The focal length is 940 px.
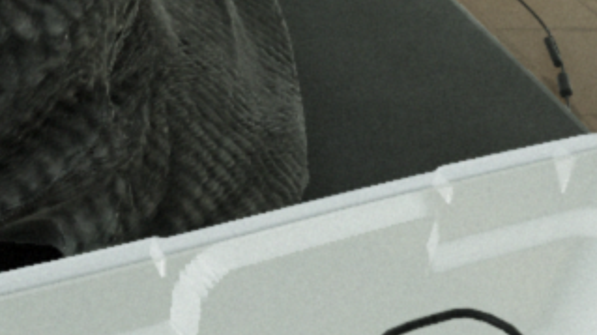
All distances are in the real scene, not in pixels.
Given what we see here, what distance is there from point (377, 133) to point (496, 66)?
183mm

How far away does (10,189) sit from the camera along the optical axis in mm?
360

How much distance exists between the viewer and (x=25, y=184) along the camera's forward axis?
1.190 ft

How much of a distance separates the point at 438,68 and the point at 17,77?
530 millimetres

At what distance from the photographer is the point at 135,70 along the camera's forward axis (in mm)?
426

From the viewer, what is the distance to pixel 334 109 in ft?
2.378

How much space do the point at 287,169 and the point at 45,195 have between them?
18.8 cm

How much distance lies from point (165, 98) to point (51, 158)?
0.290 ft

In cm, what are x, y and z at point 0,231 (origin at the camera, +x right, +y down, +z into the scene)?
(-13.9, 3.0, 42.8)

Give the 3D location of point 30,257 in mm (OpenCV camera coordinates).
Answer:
(-152, 52, 523)

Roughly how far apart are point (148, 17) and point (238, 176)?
92mm

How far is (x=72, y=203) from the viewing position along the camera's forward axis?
38.2 cm

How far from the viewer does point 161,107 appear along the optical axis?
43.6 cm

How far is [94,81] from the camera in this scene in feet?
1.233

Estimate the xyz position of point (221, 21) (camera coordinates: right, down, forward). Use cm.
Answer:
(-4.7, -8.9, 56.5)

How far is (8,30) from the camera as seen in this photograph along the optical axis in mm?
326

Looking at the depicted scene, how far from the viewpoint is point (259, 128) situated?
0.510 metres
